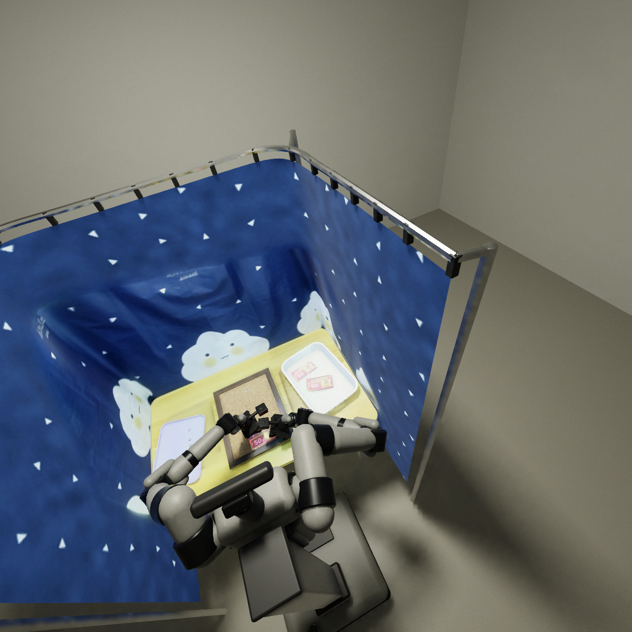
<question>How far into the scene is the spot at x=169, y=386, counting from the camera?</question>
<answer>1.58 meters</answer>
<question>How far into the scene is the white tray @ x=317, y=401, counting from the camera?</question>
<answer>1.41 meters</answer>
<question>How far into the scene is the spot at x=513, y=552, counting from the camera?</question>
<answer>1.50 meters</answer>
